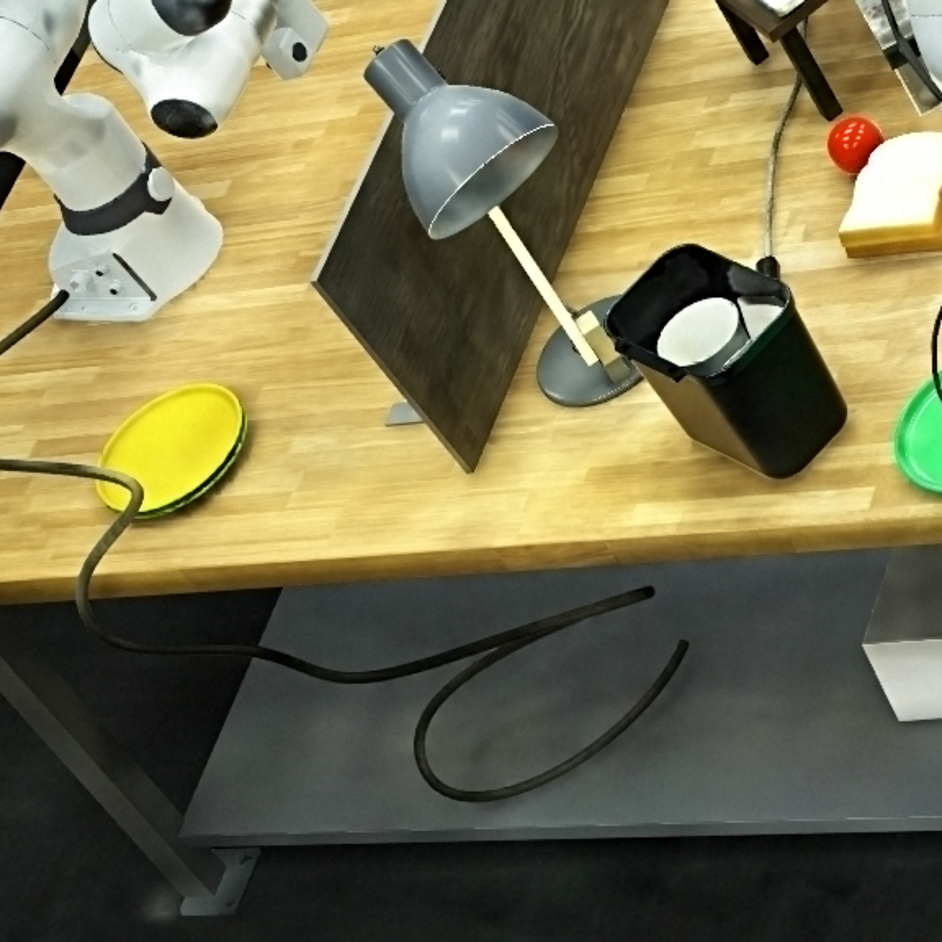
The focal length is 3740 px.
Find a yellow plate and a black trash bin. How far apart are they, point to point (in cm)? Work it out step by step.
Yellow plate: pixel (143, 445), depth ≈ 400.4 cm
Black trash bin: pixel (772, 427), depth ≈ 350.5 cm
Gap across the image ≈ 67.2 cm
Depth gap = 400.4 - 350.5 = 49.9 cm
Total distance = √(gap across the image² + depth gap²) = √(67.2² + 49.9²) = 83.7 cm
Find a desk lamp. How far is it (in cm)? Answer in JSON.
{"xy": [458, 183], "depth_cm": 333.9}
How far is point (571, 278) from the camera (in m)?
3.911
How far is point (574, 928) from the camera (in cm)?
431.3
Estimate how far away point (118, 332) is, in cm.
420.3
